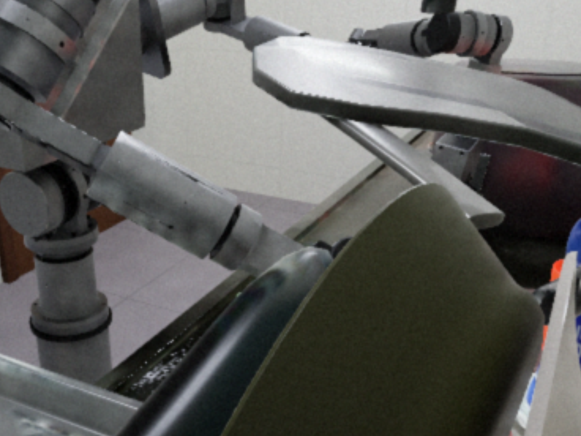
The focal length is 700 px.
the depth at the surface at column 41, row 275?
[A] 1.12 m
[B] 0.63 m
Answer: A
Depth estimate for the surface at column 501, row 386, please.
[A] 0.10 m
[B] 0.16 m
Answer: B
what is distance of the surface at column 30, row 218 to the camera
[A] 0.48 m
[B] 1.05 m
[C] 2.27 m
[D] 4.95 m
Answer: B
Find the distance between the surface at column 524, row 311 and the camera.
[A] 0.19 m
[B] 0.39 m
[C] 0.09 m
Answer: A
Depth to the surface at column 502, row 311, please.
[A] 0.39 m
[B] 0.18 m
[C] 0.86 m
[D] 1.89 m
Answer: B
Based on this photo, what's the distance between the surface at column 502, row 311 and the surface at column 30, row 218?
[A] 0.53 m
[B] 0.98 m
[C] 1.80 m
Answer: B
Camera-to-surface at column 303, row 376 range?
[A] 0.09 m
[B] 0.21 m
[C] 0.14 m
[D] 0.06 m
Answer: C
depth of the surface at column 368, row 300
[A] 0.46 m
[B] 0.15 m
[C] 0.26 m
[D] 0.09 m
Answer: B
